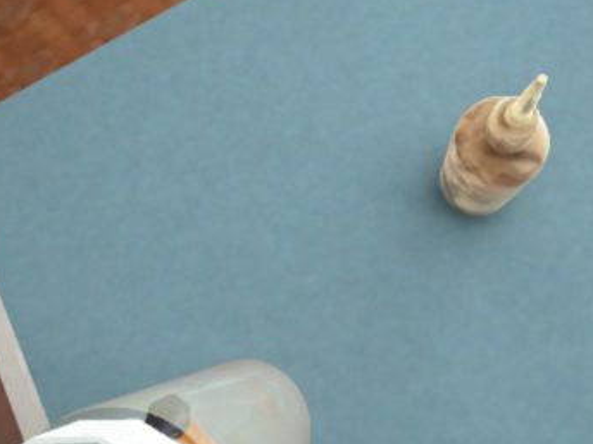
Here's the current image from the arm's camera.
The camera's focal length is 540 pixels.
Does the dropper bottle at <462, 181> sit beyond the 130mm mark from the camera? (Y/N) Y
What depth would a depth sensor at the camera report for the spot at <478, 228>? approx. 271mm
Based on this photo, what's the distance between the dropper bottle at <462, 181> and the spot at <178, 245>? approx. 156mm
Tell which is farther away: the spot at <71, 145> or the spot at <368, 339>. the spot at <71, 145>
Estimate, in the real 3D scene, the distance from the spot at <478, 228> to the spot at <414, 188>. approx. 39mm
